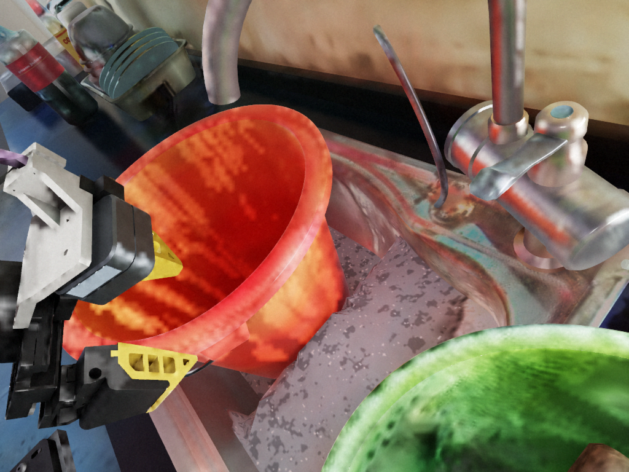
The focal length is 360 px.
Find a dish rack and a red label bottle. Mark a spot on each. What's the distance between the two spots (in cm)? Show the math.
Dish rack: at (144, 91), depth ≈ 85.7 cm
Red label bottle: at (58, 96), depth ≈ 100.0 cm
Difference across the image ≈ 30.8 cm
Depth difference = 100.0 − 85.7 = 14.3 cm
Straight-line distance = √(difference across the image² + depth difference²) = √(30.8² + 14.3²) = 34.0 cm
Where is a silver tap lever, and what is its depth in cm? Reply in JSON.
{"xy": [527, 156], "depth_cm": 21.9}
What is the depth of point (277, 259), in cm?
30.2
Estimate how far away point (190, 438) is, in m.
0.366
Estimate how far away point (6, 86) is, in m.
1.421
